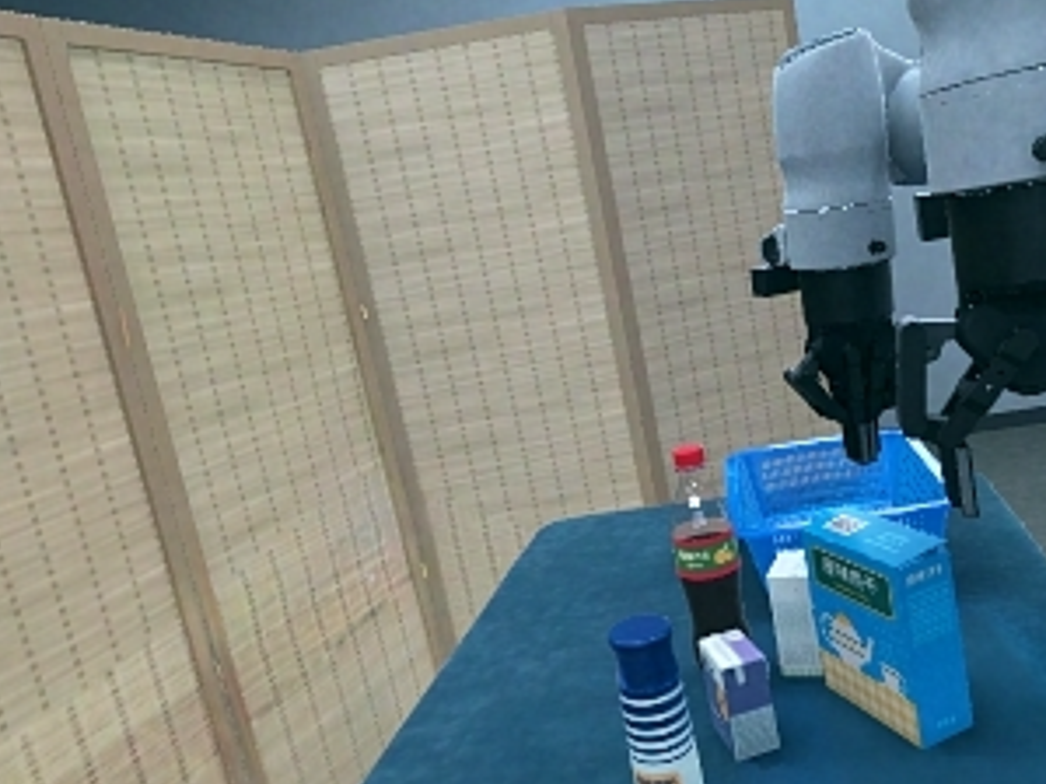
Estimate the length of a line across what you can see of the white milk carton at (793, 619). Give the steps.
Real span ≈ 11.9 cm
Edges: (782, 553), (803, 674)
Apparent span = sqrt((803 - 782)^2 + (674 - 553)^2) = 123 px
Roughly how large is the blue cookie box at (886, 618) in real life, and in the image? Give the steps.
Real span ≈ 18.8 cm
Edges: (870, 515), (905, 738)
Apparent span = sqrt((905 - 870)^2 + (738 - 515)^2) = 226 px
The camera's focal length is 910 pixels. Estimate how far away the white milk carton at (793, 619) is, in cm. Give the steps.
Depth = focal length * real span / apparent span = 910 * 11.9 / 123 = 88.0 cm
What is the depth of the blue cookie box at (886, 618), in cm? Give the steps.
Depth = focal length * real span / apparent span = 910 * 18.8 / 226 = 75.7 cm
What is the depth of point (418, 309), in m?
1.825
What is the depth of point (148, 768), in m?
1.300
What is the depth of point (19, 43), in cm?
124.9
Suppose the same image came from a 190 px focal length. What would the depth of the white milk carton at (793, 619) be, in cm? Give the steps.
Depth = focal length * real span / apparent span = 190 * 11.9 / 123 = 18.4 cm
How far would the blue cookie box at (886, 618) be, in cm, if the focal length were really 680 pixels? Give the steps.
Depth = focal length * real span / apparent span = 680 * 18.8 / 226 = 56.6 cm
